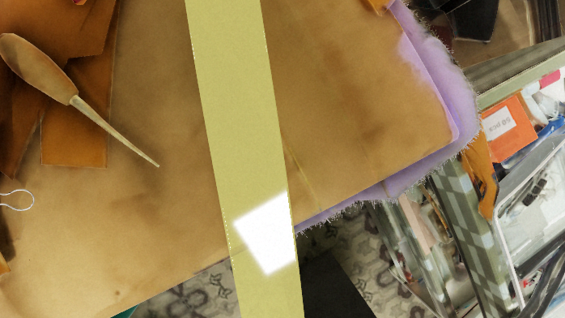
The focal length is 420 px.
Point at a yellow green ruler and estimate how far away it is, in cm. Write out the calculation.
Location: (258, 273)
Endpoints: (210, 153), (281, 142)
Apparent span = sqrt((281 - 210)^2 + (153 - 142)^2) = 72 px
True span ≈ 3.6 cm
Distance from the camera = focal length * true span / apparent span = 420 * 3.6 / 72 = 21.0 cm
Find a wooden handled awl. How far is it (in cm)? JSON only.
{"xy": [17, 51], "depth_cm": 18.2}
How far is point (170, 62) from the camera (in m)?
0.20
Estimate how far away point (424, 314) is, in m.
1.08
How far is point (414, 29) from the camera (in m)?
0.21
